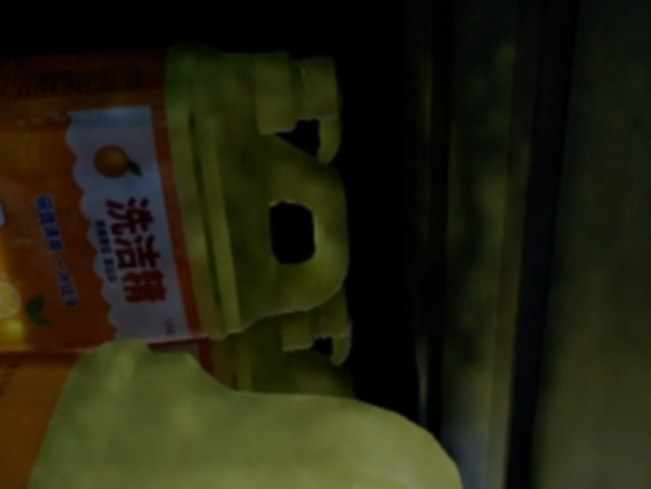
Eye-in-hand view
Question: camera to the point at 607,398 longer than camera to the yellow jug at 7,232? Yes or no?
Answer: No.

Question: Estimate depth: the point at 11,98.
Answer: 39.2 centimeters.

Question: Out of the point at 130,307 and the point at 560,268, which one is the farther away?
Answer: The point at 130,307.

Question: What depth does the camera see the point at 366,163 at?
Answer: 63.2 centimeters.

Question: How far from the camera would you say the point at 39,384 is?
Answer: 17.9 centimeters.

Question: depth from camera for the point at 5,155
Answer: 39.3 centimeters.

